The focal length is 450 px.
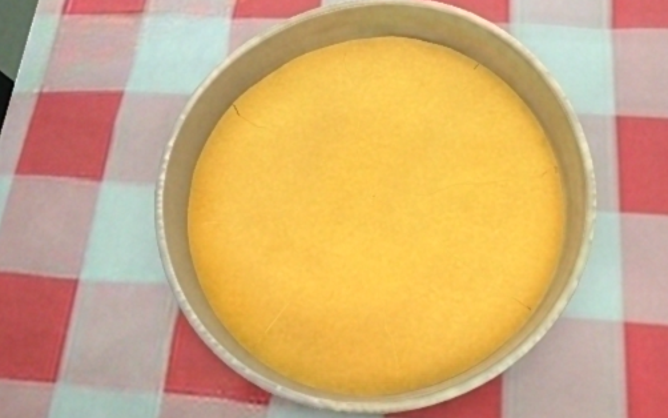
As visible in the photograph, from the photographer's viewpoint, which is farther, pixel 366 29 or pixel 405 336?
pixel 366 29

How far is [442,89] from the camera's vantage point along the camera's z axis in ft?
0.466

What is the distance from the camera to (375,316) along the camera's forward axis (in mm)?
120

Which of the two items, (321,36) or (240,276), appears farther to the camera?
(321,36)

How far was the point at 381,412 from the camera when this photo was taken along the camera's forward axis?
100 millimetres

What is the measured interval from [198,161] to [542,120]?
0.103 m

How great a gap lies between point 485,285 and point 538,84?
0.058 meters

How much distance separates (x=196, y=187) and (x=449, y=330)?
85 mm

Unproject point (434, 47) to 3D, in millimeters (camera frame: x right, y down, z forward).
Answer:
(32, -49, 148)

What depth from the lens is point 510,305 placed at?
11.6 centimetres

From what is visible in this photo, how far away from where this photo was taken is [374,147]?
5.44 inches

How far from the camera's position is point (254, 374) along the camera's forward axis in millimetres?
107

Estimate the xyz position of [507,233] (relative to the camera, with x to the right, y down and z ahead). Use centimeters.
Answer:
(4.9, 0.7, 12.3)

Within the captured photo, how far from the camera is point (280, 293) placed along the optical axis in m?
0.126

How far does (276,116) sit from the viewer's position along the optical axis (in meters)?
0.146

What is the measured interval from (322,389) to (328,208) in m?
0.051

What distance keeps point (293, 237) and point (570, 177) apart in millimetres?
78

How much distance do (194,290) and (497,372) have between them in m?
0.081

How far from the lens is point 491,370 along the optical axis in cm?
10.0

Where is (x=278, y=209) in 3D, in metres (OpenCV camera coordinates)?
(-0.015, 0.001, 0.135)

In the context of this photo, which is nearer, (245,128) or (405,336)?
(405,336)
